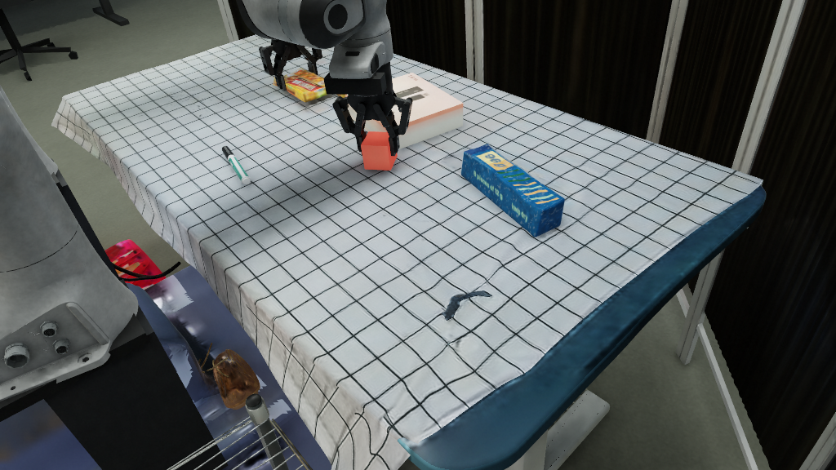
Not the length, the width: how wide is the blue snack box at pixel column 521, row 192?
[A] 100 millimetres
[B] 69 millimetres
[B]
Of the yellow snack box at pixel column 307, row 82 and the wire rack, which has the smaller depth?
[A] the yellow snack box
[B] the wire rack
[B]
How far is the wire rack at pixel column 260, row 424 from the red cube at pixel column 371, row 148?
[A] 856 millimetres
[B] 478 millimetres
[B]
